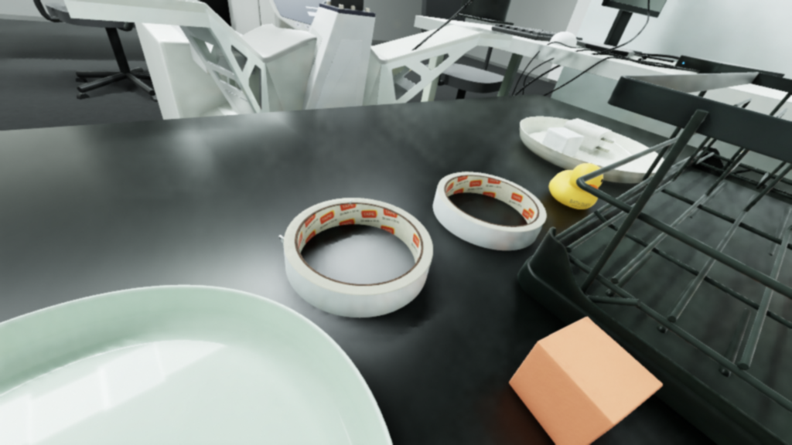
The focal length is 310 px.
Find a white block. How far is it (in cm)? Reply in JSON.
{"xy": [590, 134], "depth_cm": 42.5}
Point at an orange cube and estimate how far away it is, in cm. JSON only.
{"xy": [563, 393], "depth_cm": 12.4}
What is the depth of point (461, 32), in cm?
62.0
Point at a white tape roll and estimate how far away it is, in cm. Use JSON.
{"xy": [298, 231], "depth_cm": 19.0}
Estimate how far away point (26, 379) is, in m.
0.121
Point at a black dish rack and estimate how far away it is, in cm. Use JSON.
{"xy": [652, 97], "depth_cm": 13.1}
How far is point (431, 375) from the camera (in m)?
0.149
